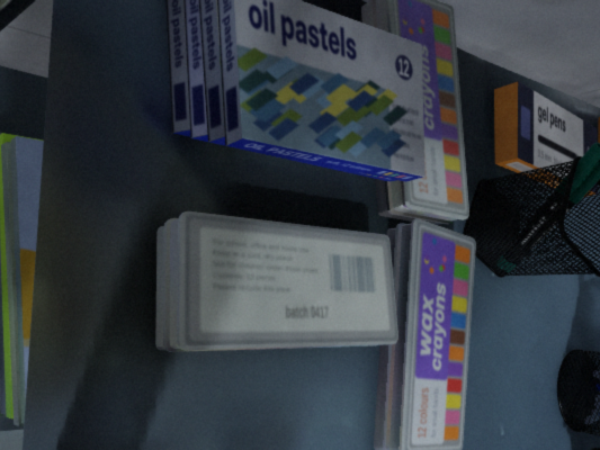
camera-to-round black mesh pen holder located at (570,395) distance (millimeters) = 684
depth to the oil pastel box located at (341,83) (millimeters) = 420
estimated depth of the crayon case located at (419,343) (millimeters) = 499
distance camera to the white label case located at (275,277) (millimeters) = 416
